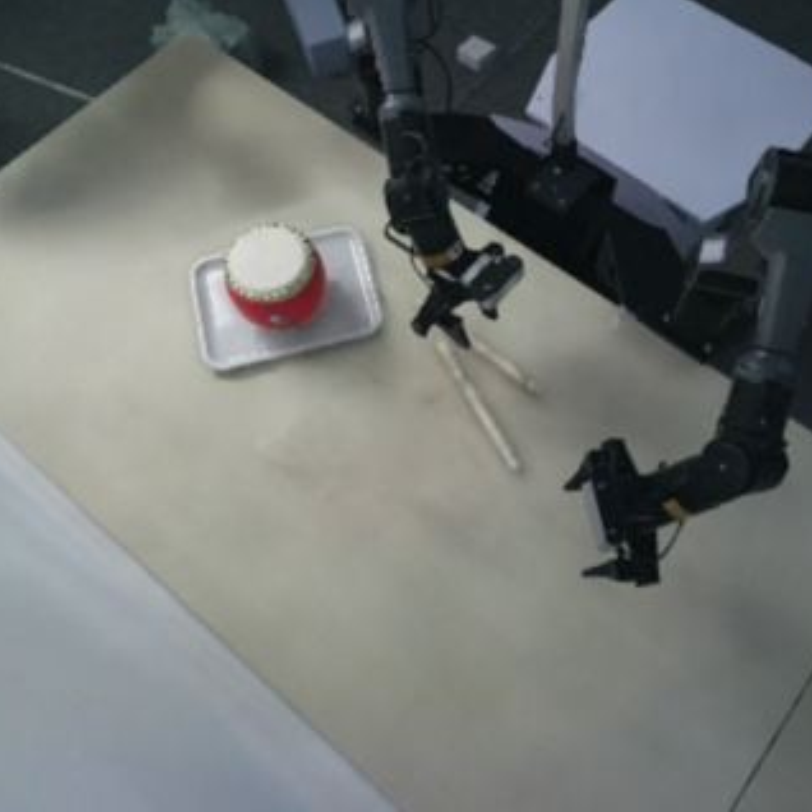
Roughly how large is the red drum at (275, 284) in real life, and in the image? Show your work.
Actual size ≈ 14.6 cm
Endpoints: (275, 224), (275, 331)
Apparent size = 331 − 224 = 107 px
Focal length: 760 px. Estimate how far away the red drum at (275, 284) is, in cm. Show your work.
Depth = focal length × actual size ÷ apparent size = 760 × 14.6 ÷ 107 = 103.7 cm
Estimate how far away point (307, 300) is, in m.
1.040
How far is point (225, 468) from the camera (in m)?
1.023
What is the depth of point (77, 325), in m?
1.108
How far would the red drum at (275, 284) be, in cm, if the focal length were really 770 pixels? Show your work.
Depth = focal length × actual size ÷ apparent size = 770 × 14.6 ÷ 107 = 105.1 cm
